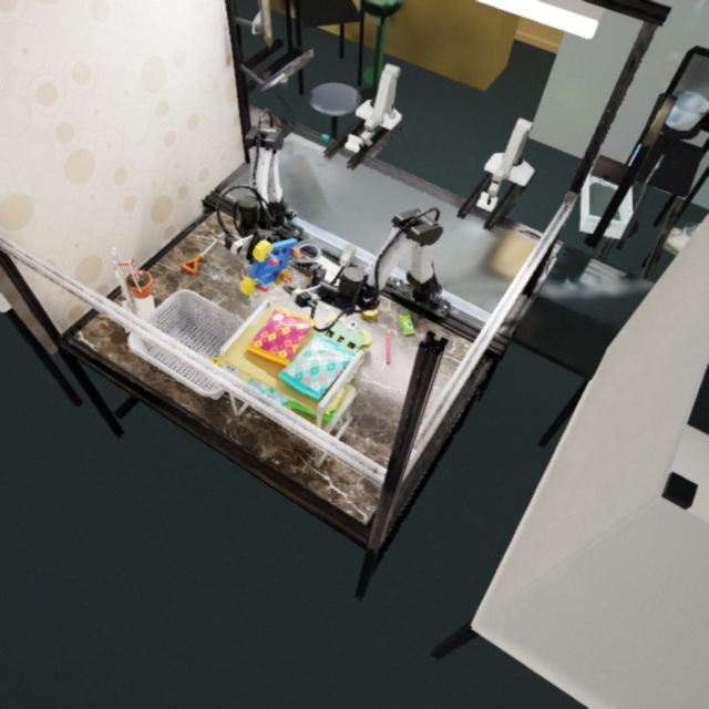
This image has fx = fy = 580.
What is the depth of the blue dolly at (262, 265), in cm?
169.6
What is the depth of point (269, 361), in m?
1.421
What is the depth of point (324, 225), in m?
2.150
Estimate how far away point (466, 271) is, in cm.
205.9
